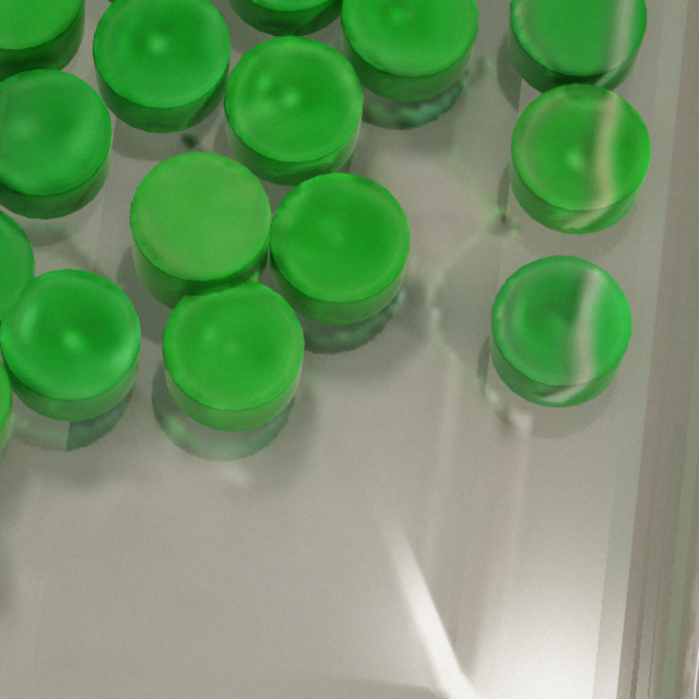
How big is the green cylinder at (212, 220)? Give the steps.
Actual size ≈ 1.9 cm
Endpoints: (132, 244), (269, 203)
Size in pixels = √((269 - 132)² + (244 - 203)²) = 143 px
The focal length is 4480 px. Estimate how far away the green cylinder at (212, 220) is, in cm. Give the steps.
Distance = focal length · actual size / size in pixels = 4480 · 1.9 / 143 = 59.5 cm
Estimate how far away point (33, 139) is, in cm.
60.9
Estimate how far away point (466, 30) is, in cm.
61.2
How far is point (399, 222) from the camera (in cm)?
60.2
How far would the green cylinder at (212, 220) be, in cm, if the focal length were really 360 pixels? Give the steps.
Distance = focal length · actual size / size in pixels = 360 · 1.9 / 143 = 4.8 cm
